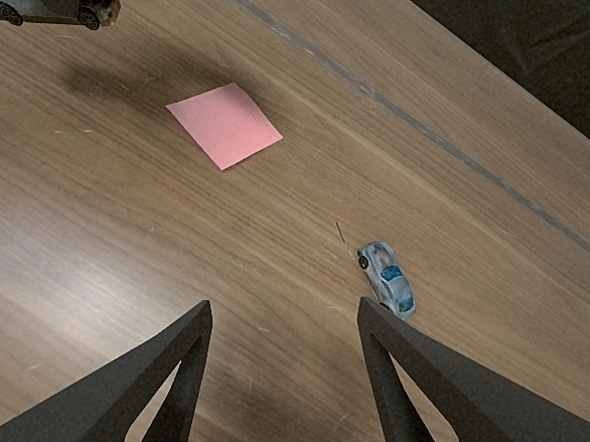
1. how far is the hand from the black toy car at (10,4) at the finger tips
23.9 cm.
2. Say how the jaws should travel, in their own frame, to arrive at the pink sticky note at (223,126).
Left: 5.4 cm, up: 6.3 cm, forward: 16.6 cm.
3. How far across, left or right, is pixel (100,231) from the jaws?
Left: 12.6 cm.
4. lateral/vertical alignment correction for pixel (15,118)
Left: 19.3 cm, up: 7.2 cm.
